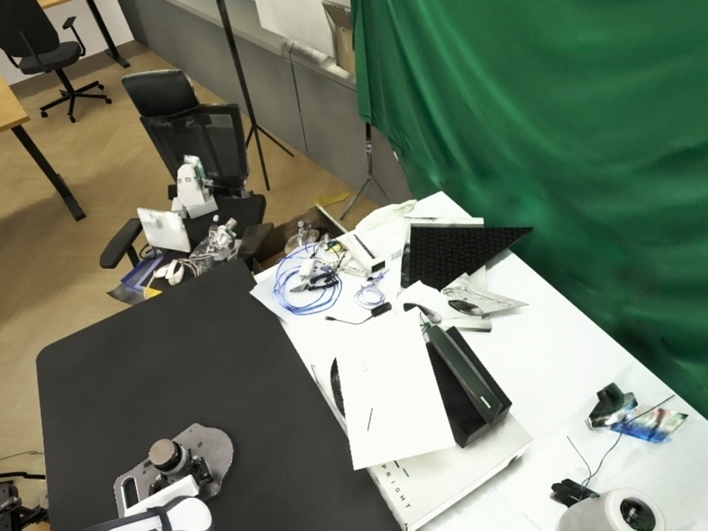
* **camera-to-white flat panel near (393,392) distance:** 93.5 centimetres.
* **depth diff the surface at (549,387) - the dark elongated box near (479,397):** 27.5 centimetres.
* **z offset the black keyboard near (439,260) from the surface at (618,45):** 41.8 centimetres.
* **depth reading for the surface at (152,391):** 116.9 centimetres.
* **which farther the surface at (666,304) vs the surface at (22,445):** The surface at (22,445).
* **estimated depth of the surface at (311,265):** 141.7 centimetres.
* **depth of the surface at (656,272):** 110.2 centimetres.
